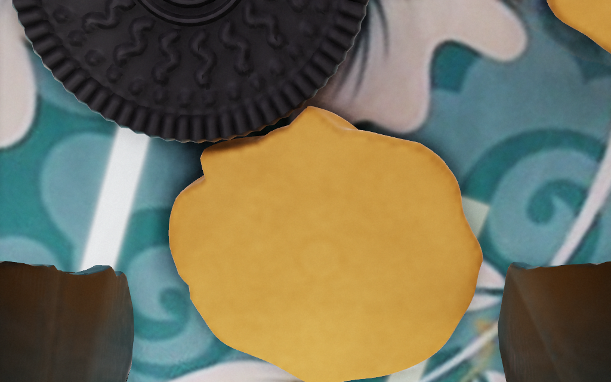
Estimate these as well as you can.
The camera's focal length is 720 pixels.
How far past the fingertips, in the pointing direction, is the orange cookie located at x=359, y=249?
0.007 m
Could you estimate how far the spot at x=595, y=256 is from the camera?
0.111 m
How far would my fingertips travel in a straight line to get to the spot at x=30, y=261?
0.048 m
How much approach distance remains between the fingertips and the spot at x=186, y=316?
0.013 m
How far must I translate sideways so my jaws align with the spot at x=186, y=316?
0.019 m left
